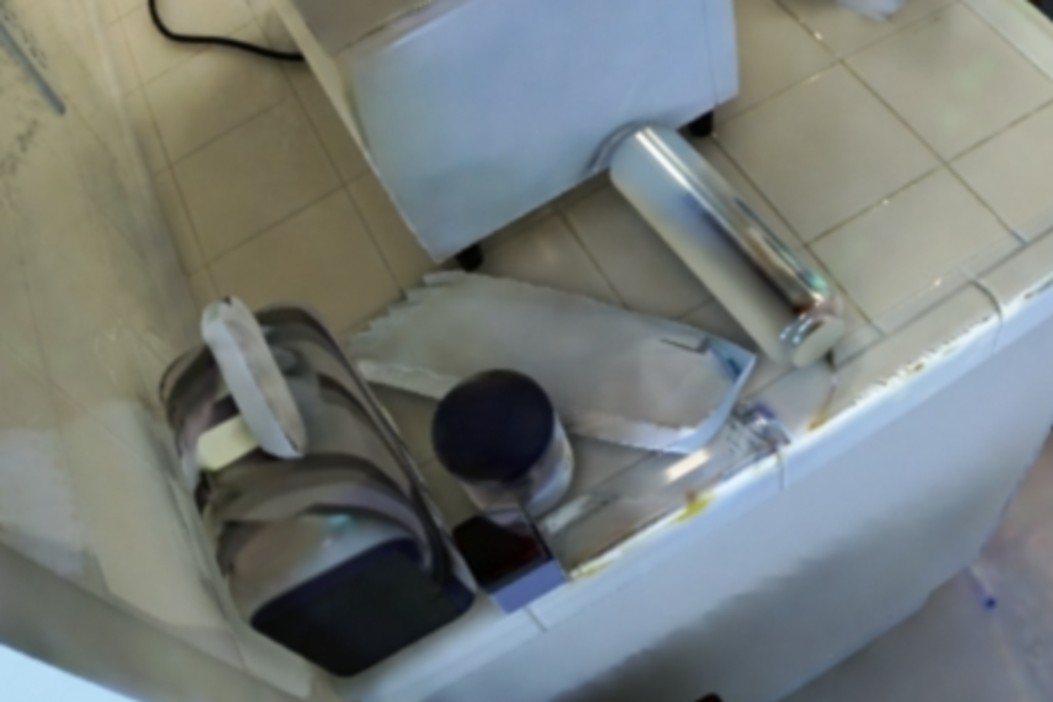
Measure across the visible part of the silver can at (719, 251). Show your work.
True size ~ 5.0 cm
Edges: (695, 275), (758, 214)
Size in pixels = sqrt((758 - 695)**2 + (275 - 214)**2) = 88 px
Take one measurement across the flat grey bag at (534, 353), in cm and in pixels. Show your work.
True size ~ 20.8 cm
Edges: (390, 316), (733, 404)
Size in pixels = sqrt((733 - 390)**2 + (404 - 316)**2) = 354 px
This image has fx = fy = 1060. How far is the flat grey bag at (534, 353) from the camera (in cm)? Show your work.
Depth = focal length * true size / size in pixels = 1060 * 20.8 / 354 = 62.3 cm
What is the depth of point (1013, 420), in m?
0.830
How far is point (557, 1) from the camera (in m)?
0.524
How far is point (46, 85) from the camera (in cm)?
60.8
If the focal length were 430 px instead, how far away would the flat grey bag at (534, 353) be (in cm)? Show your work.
Depth = focal length * true size / size in pixels = 430 * 20.8 / 354 = 25.3 cm
